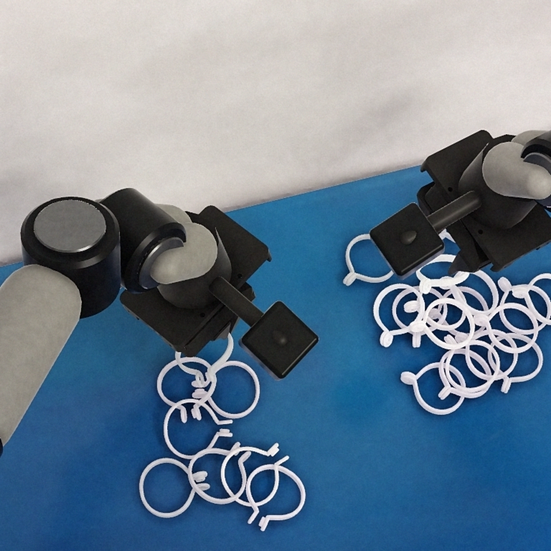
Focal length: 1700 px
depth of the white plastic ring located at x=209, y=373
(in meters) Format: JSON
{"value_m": 1.32}
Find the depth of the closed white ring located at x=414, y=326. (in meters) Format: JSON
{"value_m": 1.39}
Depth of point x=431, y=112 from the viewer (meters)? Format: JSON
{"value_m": 1.41}
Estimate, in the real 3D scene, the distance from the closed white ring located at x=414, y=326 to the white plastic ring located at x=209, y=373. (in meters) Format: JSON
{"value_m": 0.18}
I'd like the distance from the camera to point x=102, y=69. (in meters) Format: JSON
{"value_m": 1.19}
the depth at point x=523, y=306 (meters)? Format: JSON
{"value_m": 1.42}
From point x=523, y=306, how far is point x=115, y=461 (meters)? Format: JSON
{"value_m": 0.36}
